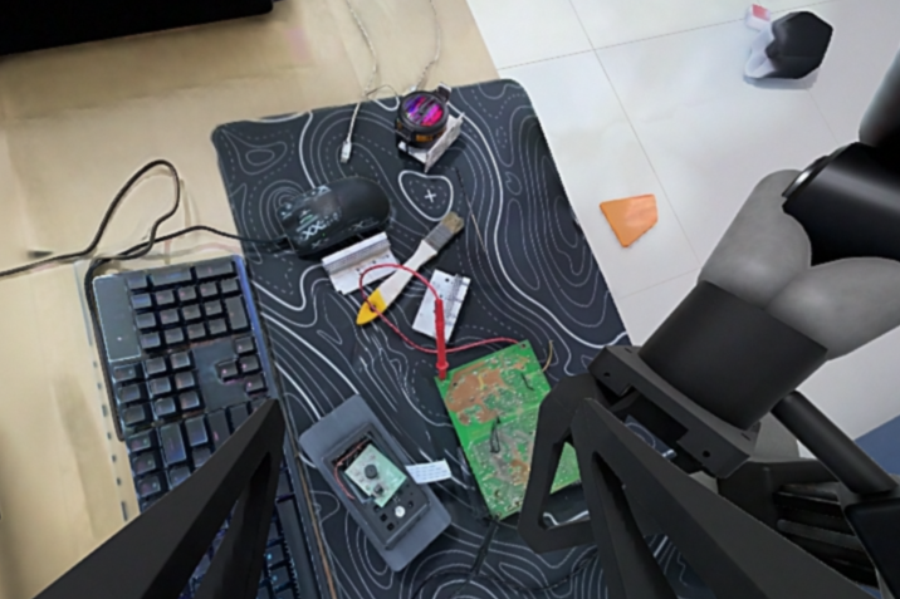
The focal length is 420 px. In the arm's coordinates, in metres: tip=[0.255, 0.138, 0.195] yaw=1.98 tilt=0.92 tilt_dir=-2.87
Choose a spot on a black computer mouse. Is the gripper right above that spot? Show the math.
Black computer mouse: pixel (362, 196)
Where the gripper would land: (359, 414)
Error right in the image: about -0.001 m
Error up in the image: about 0.231 m
Image right, in the arm's axes = (cos(yaw), sin(yaw)) = (cos(1.98), sin(1.98)) = (-0.398, 0.917)
Image up, in the arm's axes = (-sin(yaw), cos(yaw)) = (-0.917, -0.398)
Move = error right * image right + error up * image up = -0.001 * (-0.398, 0.917) + 0.231 * (-0.917, -0.398) = (-0.211, -0.093) m
Target = tip + move = (0.255, 0.138) + (-0.211, -0.093) = (0.044, 0.045) m
Distance to move = sqrt((-0.211)^2 + (-0.093)^2) = 0.231 m
Lined up (within 0.02 m)? 0.231 >= 0.02, so no
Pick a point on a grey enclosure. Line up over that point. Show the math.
Grey enclosure: pixel (324, 438)
Where the gripper would land: (359, 414)
Error right in the image: about -0.031 m
Error up in the image: about -0.023 m
Image right, in the arm's axes = (cos(yaw), sin(yaw)) = (cos(1.98), sin(1.98)) = (-0.398, 0.917)
Image up, in the arm's axes = (-sin(yaw), cos(yaw)) = (-0.917, -0.398)
Move = error right * image right + error up * image up = -0.031 * (-0.398, 0.917) + (-0.023) * (-0.917, -0.398) = (0.033, -0.019) m
Target = tip + move = (0.255, 0.138) + (0.033, -0.019) = (0.288, 0.119) m
Distance to move = sqrt(0.033^2 + (-0.019)^2) = 0.038 m
Lined up to begin with (within 0.02 m)? 0.038 >= 0.02, so no
